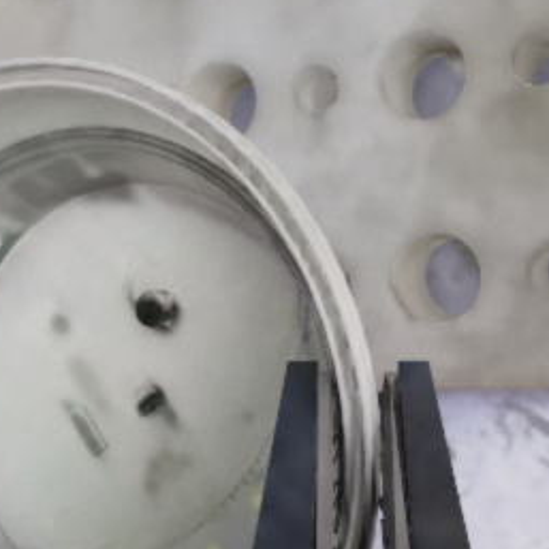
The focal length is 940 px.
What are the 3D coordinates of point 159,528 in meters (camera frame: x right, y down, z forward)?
(-0.021, 0.047, 0.182)

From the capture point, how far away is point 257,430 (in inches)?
6.81

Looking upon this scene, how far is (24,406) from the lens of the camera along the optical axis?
0.195 m

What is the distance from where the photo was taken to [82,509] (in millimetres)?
190

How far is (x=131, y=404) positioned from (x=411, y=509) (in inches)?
3.22

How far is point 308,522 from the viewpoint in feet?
0.376

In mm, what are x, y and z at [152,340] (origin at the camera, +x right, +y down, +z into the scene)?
(-23, 12, 182)

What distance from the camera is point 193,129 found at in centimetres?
14.0

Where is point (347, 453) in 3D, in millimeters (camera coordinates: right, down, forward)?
(10, 24, 131)

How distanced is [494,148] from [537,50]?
0.037 m

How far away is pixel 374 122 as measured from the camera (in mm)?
283

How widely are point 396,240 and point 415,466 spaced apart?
0.548ft

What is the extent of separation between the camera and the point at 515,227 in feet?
0.873

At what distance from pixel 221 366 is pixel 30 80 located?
6.1 cm

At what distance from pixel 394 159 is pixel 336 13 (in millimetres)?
50

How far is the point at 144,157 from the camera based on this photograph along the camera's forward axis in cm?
17.0

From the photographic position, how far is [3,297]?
19.6cm
